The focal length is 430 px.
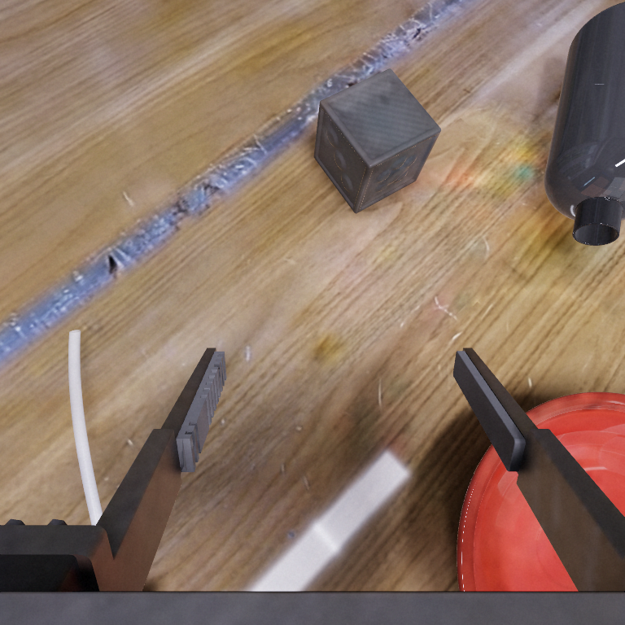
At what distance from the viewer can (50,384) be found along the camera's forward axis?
0.841 ft

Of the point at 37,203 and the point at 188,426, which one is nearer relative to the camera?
the point at 188,426

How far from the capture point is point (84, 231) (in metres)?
0.287

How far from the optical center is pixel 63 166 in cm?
30.0

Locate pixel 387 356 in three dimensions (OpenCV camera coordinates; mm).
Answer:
(48, 28, 276)

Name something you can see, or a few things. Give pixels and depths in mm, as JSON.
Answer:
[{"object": "dark grey block", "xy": [374, 149], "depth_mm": 258}]

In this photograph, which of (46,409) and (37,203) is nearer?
(46,409)

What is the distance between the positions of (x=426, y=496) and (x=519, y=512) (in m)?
0.051

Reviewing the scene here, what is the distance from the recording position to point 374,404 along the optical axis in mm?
266

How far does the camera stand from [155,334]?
26.9cm

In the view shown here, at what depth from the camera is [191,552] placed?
235mm

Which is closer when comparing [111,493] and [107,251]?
[111,493]

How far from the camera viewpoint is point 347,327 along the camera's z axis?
0.916 feet

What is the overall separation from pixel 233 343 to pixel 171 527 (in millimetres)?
108

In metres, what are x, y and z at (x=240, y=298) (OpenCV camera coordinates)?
(-0.046, -0.009, 0.280)

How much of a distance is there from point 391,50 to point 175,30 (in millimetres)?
173

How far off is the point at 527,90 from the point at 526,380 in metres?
0.236

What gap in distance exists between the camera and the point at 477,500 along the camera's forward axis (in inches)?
7.95
